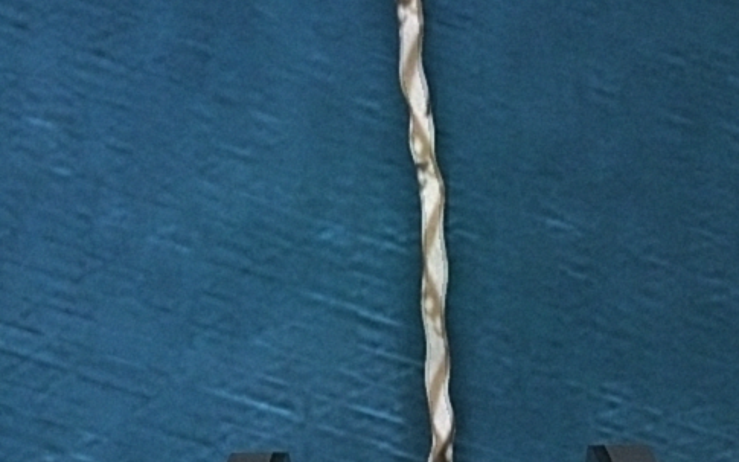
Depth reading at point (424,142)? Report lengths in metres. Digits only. 0.238
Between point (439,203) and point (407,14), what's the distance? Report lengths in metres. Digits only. 0.035
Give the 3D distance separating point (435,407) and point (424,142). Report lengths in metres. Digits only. 0.050
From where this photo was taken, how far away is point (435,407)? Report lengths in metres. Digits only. 0.244
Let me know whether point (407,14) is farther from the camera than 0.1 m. Yep.
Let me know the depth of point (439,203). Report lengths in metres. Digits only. 0.240
